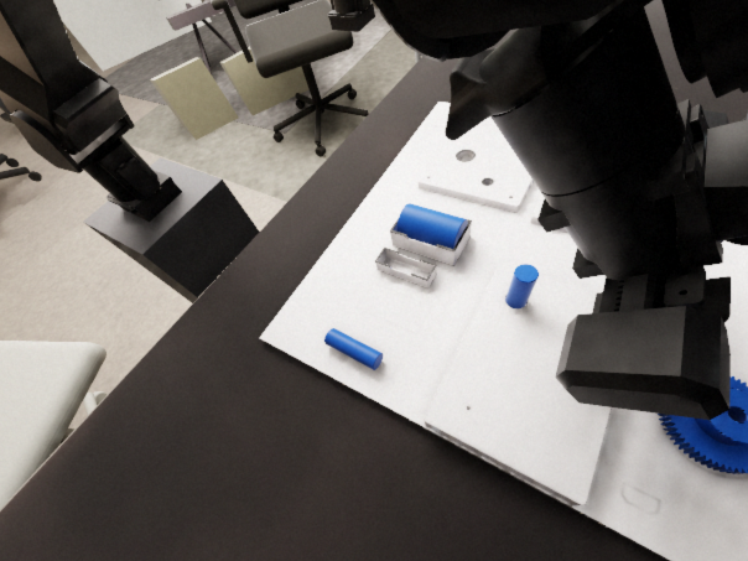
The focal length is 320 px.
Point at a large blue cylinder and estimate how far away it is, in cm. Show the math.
Pixel: (429, 223)
Endpoints: (399, 217), (460, 235)
Size in pixels = √((460 - 399)² + (235 - 217)²) = 64 px
True size ≈ 5.9 cm
Distance = focal length · true size / size in pixels = 320 · 5.9 / 64 = 29.5 cm
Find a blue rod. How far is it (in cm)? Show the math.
Pixel: (372, 362)
Endpoints: (325, 334), (380, 362)
Size in pixels = √((380 - 325)² + (362 - 334)²) = 62 px
True size ≈ 5.1 cm
Distance = focal length · true size / size in pixels = 320 · 5.1 / 62 = 26.3 cm
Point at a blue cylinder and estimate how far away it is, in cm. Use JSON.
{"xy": [529, 275], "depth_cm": 22.3}
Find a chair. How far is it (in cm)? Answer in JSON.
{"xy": [316, 42], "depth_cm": 148.1}
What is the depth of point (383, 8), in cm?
11.1
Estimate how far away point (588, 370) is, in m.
0.150
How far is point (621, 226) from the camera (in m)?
0.146
